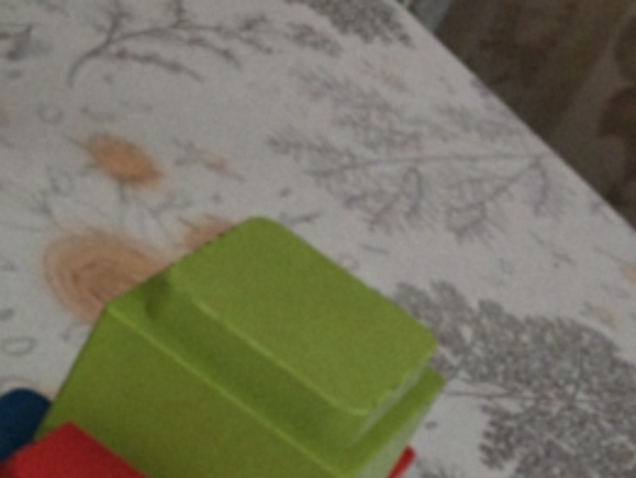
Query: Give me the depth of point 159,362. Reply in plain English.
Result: I'd say 199 millimeters.
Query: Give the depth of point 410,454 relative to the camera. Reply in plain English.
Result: That's 242 millimeters.
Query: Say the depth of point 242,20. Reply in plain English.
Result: 553 millimeters or so.
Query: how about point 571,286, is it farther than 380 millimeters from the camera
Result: yes
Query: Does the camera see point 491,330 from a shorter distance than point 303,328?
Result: no
